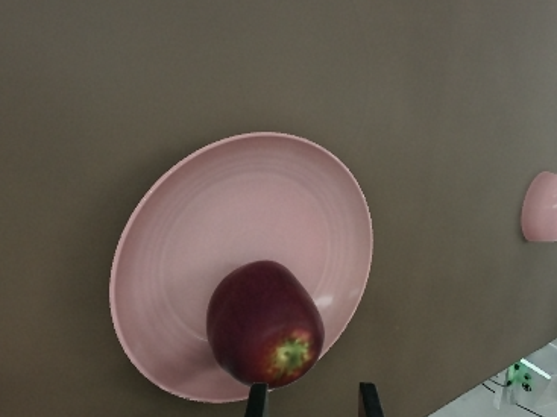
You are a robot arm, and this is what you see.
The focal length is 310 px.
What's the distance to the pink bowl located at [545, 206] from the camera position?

Looks like 42.5 cm.

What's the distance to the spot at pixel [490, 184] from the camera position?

Looks like 39.5 cm.

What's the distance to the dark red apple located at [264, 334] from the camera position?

Looks like 16.9 cm.

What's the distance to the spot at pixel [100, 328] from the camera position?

Looks like 21.3 cm.

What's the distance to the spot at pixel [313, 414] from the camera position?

Looks like 31.5 cm.

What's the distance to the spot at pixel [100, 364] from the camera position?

Looks like 21.7 cm.

